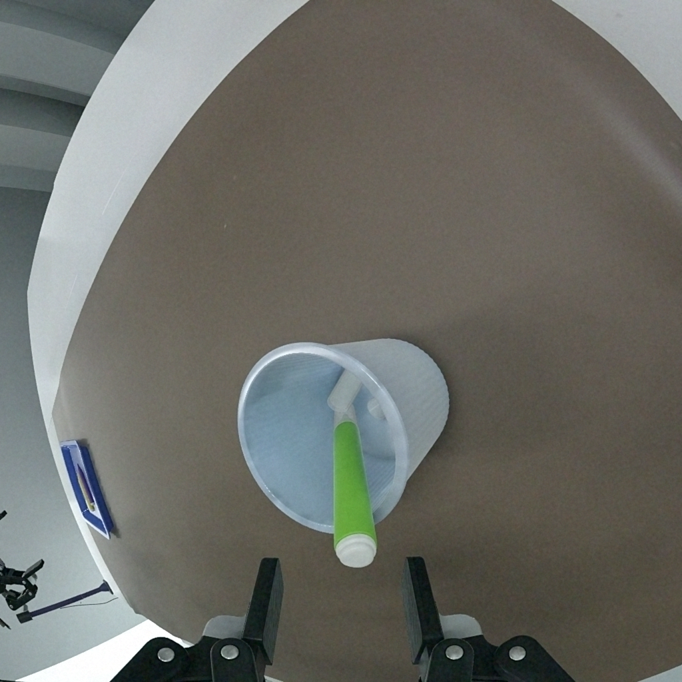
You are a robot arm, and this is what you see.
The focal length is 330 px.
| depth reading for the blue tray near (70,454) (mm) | 759 |
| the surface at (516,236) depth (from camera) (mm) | 173 |
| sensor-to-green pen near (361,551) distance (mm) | 97 |
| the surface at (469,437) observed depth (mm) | 196 |
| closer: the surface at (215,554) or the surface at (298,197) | surface at (298,197) |
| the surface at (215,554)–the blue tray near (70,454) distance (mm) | 794 |
